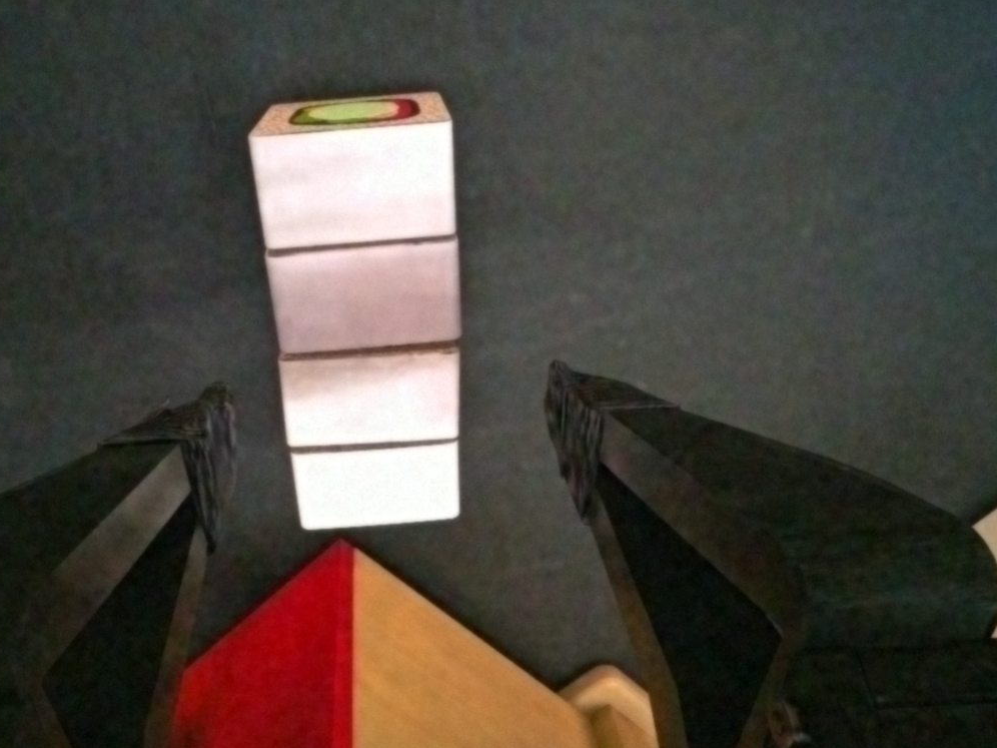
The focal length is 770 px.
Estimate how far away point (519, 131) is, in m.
0.174
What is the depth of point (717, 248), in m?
0.190
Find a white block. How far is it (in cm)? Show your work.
Location: (392, 144)
Edge pixels: (254, 178), (453, 162)
Size in the image = sqrt((453 - 254)^2 + (178 - 162)^2) = 200 px
Actual size: about 3.6 cm
Distance = focal length * actual size / size in the image = 770 * 3.6 / 200 = 13.9 cm
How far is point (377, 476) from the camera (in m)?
0.172
